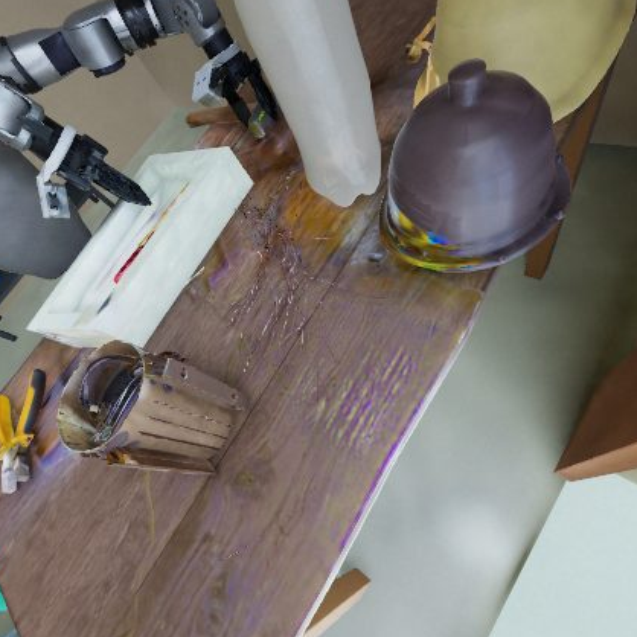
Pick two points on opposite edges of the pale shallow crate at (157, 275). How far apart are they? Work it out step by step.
True span: about 40.6 cm
Edge pixels: (77, 347), (219, 147)
Apparent span = sqrt((219 - 77)^2 + (347 - 147)^2) = 245 px
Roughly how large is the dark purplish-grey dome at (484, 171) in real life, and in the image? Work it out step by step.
True span: about 18.5 cm
Edge pixels: (393, 147), (569, 194)
Apparent span = sqrt((569 - 393)^2 + (194 - 147)^2) = 182 px
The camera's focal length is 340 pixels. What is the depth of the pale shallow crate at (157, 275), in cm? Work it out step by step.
Distance = focal length * true span / apparent span = 340 * 40.6 / 245 = 56.3 cm
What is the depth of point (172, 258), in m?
0.534
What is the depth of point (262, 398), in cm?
42.6
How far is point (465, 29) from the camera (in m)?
0.374
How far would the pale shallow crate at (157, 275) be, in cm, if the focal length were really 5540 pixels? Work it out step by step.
Distance = focal length * true span / apparent span = 5540 * 40.6 / 245 = 918.1 cm
